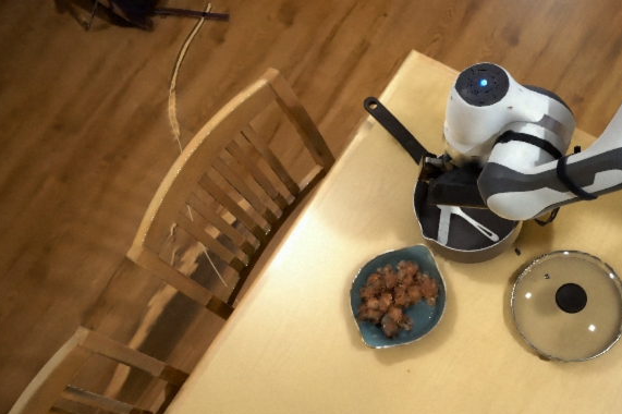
The true width of the bowl is 0.6 ft.
The bowl appears at a camera distance of 4.7 ft.
Measured in 3D, the distance from the glass lid at (586, 311) to the bowl at (427, 319) is 0.9 ft.
The estimated depth of the glass lid from the camera is 4.4 ft.
